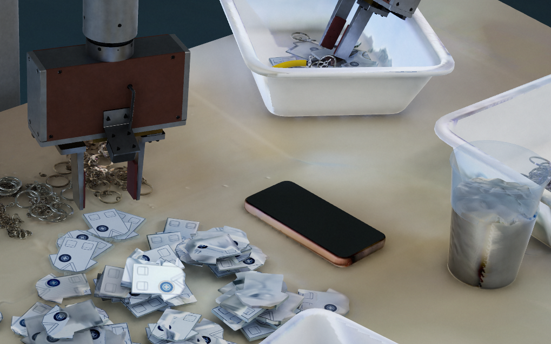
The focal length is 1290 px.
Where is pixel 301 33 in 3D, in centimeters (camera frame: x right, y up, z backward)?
(3.6, 19.1, -177.9)

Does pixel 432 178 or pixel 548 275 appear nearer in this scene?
pixel 548 275

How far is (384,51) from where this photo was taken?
1710 millimetres

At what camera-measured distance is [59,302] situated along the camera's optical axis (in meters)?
1.215

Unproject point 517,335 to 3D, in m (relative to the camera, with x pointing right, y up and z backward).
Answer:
(0.232, -0.157, -1.236)

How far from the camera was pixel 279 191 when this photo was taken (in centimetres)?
140.2

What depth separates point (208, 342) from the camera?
3.823ft

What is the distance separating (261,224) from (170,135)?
0.685 feet

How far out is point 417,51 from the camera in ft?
5.336

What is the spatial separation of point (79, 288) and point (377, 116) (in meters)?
0.511

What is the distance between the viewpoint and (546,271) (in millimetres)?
1334

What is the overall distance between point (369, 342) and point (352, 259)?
0.728ft

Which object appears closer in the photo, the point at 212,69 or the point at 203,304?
the point at 203,304

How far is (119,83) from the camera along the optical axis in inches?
49.02

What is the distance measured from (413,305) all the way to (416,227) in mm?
143

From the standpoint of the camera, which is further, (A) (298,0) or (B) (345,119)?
(A) (298,0)

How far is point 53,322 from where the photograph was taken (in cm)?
115.0
